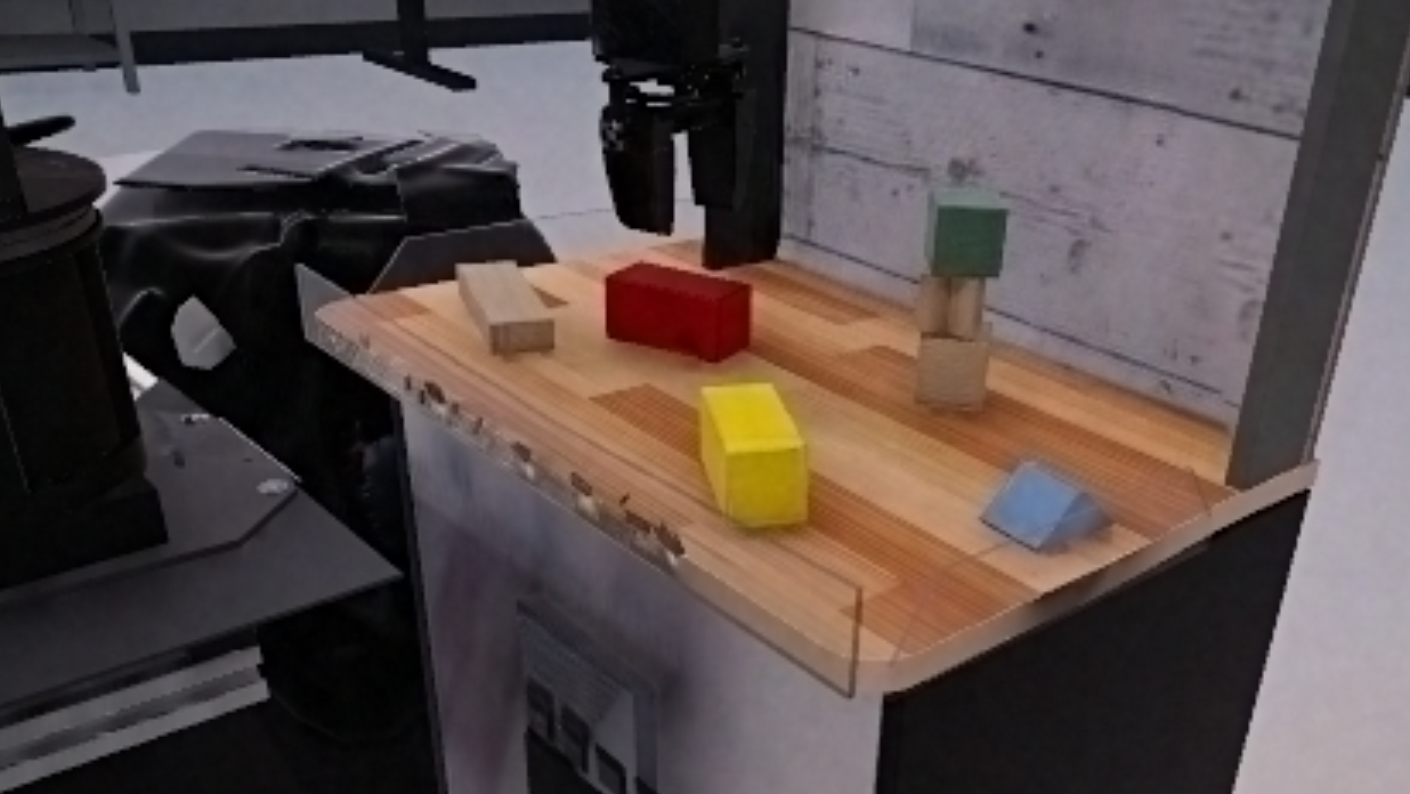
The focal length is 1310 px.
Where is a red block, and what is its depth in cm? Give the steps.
Pixel: (699, 319)
Endpoints: (606, 296), (752, 328)
Size in pixels = √((752 - 606)² + (328 - 296)²) = 149 px
Real size ≈ 6.7 cm
Depth = focal length × real size / size in pixels = 1310 × 6.7 / 149 = 58.9 cm
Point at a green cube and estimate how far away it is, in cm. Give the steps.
Pixel: (966, 220)
Endpoints: (966, 189), (966, 277)
Size in pixels = 277 - 189 = 88 px
Real size ≈ 3.6 cm
Depth = focal length × real size / size in pixels = 1310 × 3.6 / 88 = 53.6 cm
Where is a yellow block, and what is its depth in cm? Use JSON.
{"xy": [761, 494], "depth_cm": 44.0}
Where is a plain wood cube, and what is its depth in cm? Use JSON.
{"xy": [956, 371], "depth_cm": 54.2}
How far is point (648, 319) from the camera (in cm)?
58.3
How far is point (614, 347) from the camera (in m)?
0.594
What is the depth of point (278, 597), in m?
0.362
